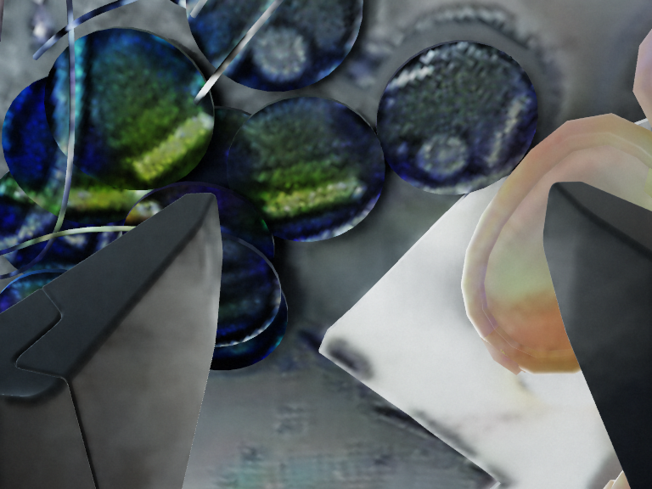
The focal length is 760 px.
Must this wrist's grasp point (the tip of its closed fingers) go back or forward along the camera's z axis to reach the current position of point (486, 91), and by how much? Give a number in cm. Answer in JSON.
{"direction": "forward", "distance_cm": 4.3}

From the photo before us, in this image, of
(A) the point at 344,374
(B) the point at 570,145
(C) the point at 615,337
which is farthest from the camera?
(A) the point at 344,374

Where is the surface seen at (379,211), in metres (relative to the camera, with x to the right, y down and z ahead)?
(0.012, -0.007, 0.168)

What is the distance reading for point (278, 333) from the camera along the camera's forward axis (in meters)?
0.181

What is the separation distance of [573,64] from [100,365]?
0.396 feet

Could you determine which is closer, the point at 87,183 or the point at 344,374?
the point at 87,183

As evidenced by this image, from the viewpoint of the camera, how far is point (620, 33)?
14.9 centimetres

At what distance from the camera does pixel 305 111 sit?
15.1 centimetres

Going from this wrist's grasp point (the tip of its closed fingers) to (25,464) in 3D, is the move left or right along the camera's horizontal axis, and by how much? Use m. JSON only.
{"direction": "left", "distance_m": 0.029}

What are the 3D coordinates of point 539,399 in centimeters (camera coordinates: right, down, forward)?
(5.4, 3.9, 19.3)

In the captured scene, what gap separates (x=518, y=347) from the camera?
0.157 m

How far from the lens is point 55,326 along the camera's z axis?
2.61 inches

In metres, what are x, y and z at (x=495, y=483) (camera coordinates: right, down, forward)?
(0.047, 0.066, 0.210)

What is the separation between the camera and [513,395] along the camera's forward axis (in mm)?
193

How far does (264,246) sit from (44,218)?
0.049m

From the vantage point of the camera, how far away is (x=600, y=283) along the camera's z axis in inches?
3.52

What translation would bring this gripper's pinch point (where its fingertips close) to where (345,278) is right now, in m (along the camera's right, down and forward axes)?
(-0.003, 0.011, 0.068)

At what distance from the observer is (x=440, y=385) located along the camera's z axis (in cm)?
19.1

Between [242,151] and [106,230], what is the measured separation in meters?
0.032

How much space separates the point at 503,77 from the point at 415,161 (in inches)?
0.96

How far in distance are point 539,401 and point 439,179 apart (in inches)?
2.74

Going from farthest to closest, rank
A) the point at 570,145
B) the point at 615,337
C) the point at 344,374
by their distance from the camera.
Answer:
the point at 344,374 > the point at 570,145 > the point at 615,337

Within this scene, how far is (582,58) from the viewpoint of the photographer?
0.497 ft

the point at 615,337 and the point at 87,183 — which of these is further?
the point at 87,183

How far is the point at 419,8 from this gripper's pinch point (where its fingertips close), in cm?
5.7

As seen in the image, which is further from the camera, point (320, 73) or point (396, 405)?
point (396, 405)
